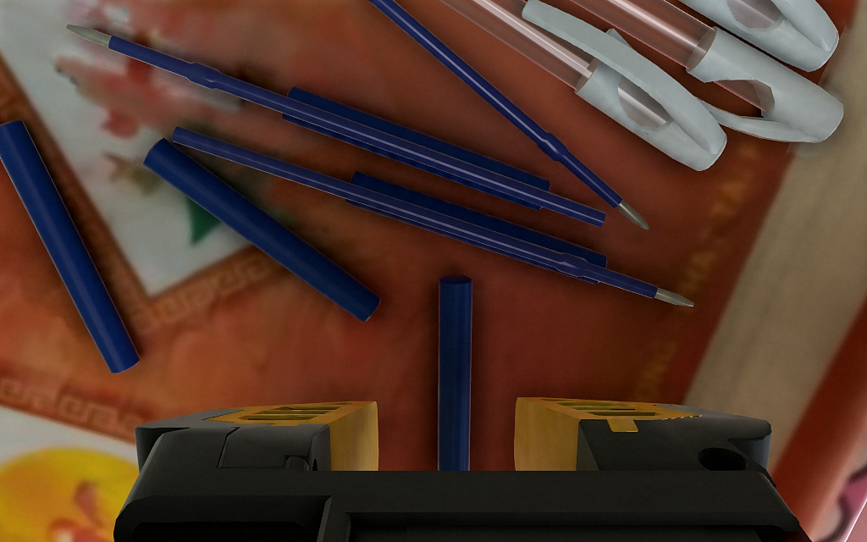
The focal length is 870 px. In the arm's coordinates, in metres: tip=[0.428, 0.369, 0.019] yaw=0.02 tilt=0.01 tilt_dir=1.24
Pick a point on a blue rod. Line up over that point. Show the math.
Blue rod: at (43, 190)
Where the gripper would land: (447, 419)
Offset right in the image ≈ -0.080 m
Offset up in the image ≈ 0.050 m
Image right, in the arm's axes = (cos(yaw), sin(yaw)) = (cos(0.02), sin(0.02)) = (1.000, 0.020)
Image up, in the arm's axes = (-sin(yaw), cos(yaw)) = (-0.020, 1.000)
Move = offset right * image right + offset up * image up = -0.080 * (1.000, 0.020) + 0.050 * (-0.020, 1.000) = (-0.081, 0.048) m
New position = tip + move = (0.428, 0.369) + (-0.081, 0.048) = (0.347, 0.417) m
Length of the move = sqrt((-0.081)^2 + 0.048^2) = 0.094 m
Lined up to begin with (within 0.02 m)? 0.094 >= 0.02, so no
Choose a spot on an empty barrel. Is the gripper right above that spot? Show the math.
Empty barrel: at (620, 88)
Where the gripper would land: (447, 419)
Offset right in the image ≈ 0.032 m
Offset up in the image ≈ 0.070 m
Image right, in the arm's axes = (cos(yaw), sin(yaw)) = (cos(0.02), sin(0.02)) = (1.000, 0.020)
Image up, in the arm's axes = (-sin(yaw), cos(yaw)) = (-0.020, 1.000)
Move = offset right * image right + offset up * image up = 0.032 * (1.000, 0.020) + 0.070 * (-0.020, 1.000) = (0.031, 0.071) m
New position = tip + move = (0.428, 0.369) + (0.031, 0.071) = (0.459, 0.440) m
Length of the move = sqrt(0.031^2 + 0.071^2) = 0.077 m
Lined up (within 0.02 m)? 0.077 >= 0.02, so no
